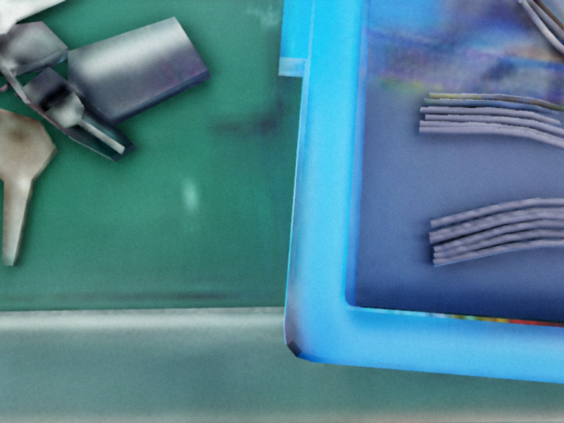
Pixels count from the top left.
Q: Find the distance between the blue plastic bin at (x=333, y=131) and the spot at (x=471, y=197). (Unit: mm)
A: Approximately 110 mm
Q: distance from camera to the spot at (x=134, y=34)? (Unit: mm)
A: Approximately 287 mm
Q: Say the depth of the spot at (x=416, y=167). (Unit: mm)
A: Approximately 278 mm
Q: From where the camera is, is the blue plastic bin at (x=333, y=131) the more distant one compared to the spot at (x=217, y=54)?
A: No
